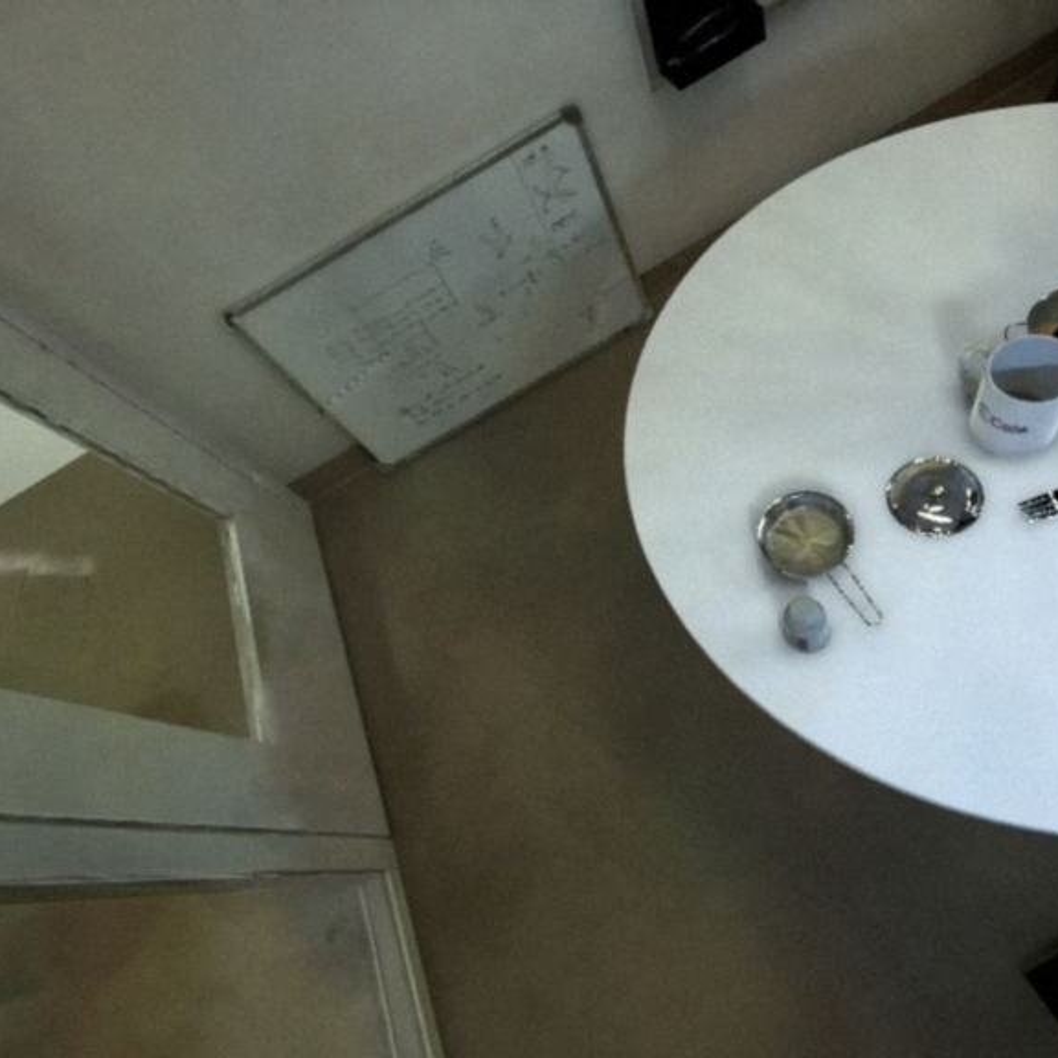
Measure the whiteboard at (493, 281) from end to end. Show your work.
True span ≈ 89.2 cm
Endpoints: (303, 396), (613, 209)
Apparent span = √((613 − 303)² + (396 − 209)²) = 362 px
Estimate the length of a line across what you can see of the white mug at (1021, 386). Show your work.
True span ≈ 12.1 cm
Endpoints: (1015, 336), (1029, 453)
Apparent span = √((1029 − 1015)² + (453 − 336)²) = 118 px
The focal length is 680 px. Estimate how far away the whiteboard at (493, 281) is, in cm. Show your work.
Distance = focal length × true span / apparent span = 680 × 89.2 / 362 = 167.6 cm
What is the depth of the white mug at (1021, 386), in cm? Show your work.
Distance = focal length × true span / apparent span = 680 × 12.1 / 118 = 69.7 cm
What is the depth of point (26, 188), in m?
1.170
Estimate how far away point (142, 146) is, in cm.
119.1
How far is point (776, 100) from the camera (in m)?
1.634
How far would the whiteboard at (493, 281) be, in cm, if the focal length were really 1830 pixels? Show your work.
Distance = focal length × true span / apparent span = 1830 × 89.2 / 362 = 450.9 cm
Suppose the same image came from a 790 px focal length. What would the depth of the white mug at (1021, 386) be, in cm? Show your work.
Distance = focal length × true span / apparent span = 790 × 12.1 / 118 = 81.0 cm
